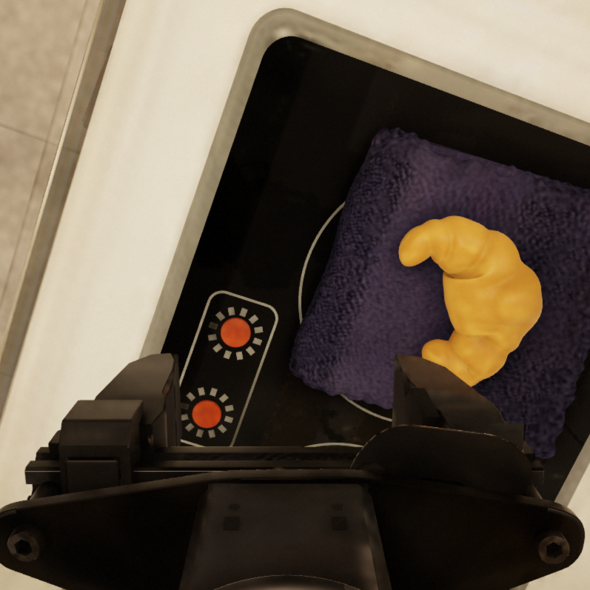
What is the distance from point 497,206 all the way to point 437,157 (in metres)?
0.030

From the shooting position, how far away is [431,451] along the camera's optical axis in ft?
0.458

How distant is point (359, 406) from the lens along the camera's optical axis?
1.049 feet

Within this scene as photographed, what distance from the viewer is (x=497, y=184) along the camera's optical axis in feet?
0.942

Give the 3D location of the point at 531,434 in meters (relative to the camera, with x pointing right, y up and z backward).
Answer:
(0.093, -0.055, -0.309)

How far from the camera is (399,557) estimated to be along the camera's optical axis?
0.134m

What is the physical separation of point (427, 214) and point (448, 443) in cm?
15.8

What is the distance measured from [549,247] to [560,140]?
0.041 m

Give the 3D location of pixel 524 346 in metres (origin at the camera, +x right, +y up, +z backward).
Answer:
(0.089, -0.020, -0.303)

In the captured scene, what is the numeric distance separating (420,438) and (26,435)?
22.8 cm

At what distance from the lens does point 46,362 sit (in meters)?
0.314

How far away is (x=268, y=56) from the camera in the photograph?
28.8cm

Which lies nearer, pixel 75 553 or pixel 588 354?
pixel 75 553

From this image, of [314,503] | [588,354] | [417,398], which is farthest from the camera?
[588,354]

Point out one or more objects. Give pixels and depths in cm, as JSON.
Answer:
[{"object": "orange yellow croissant", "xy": [485, 320], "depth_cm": 27.6}]

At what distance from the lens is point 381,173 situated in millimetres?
282

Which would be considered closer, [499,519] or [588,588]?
[499,519]

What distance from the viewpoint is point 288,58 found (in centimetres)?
28.8
